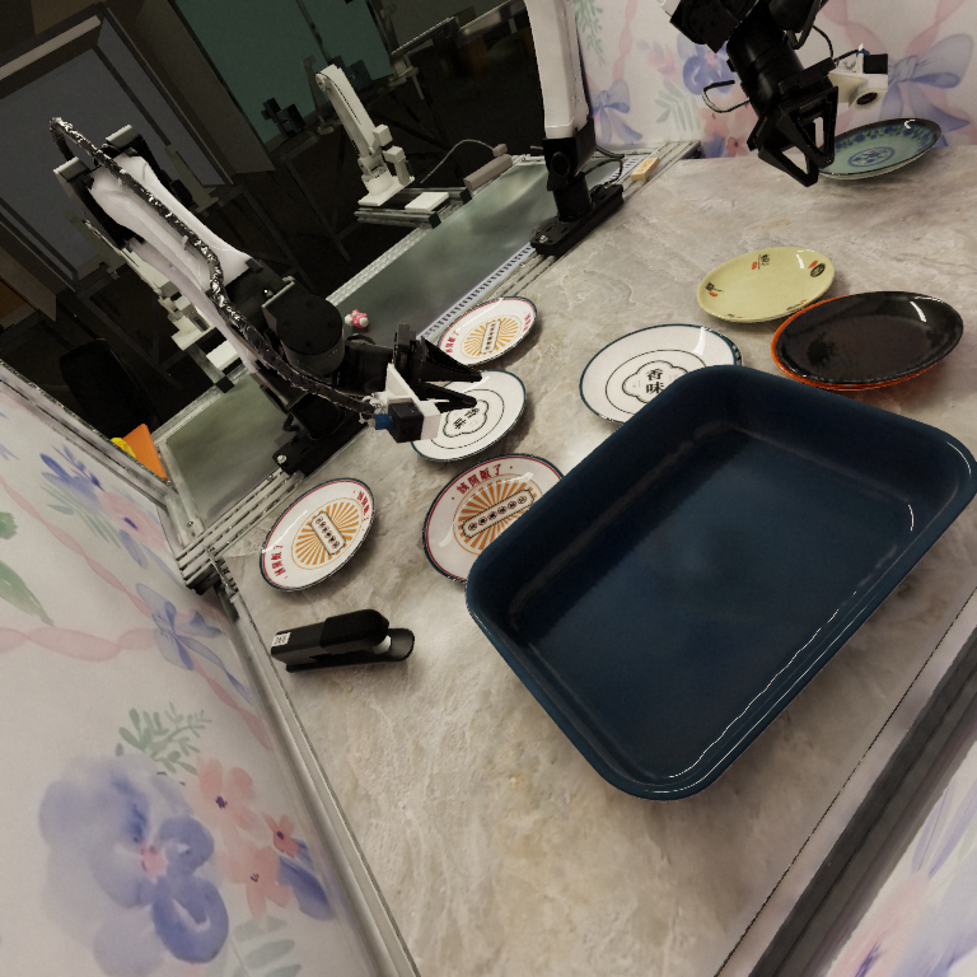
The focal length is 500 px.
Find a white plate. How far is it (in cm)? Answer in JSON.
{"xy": [325, 531], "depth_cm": 67.7}
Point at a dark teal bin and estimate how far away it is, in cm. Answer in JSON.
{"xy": [627, 597], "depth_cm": 45.3}
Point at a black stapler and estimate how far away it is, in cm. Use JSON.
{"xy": [356, 629], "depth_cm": 47.9}
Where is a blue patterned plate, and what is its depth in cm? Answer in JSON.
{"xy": [855, 150], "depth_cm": 75.6}
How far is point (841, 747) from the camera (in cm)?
33.5
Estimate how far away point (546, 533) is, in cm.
48.4
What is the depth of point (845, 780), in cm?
32.4
